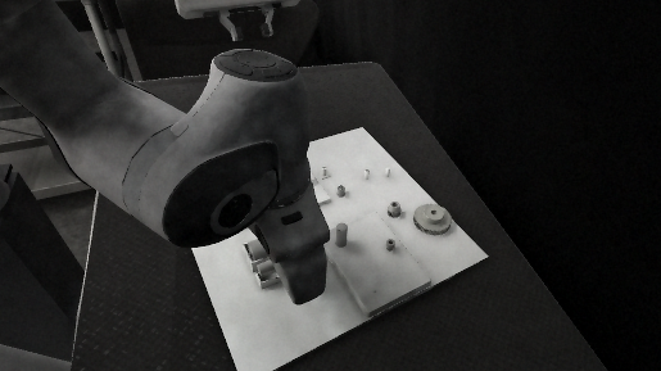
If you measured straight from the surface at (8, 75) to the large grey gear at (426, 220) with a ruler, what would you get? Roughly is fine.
Approx. 52 cm
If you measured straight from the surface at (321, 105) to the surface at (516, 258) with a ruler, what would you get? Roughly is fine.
Approx. 53 cm
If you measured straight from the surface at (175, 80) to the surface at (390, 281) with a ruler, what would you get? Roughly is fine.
Approx. 72 cm
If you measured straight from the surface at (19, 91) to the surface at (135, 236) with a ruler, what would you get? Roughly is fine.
Approx. 38 cm
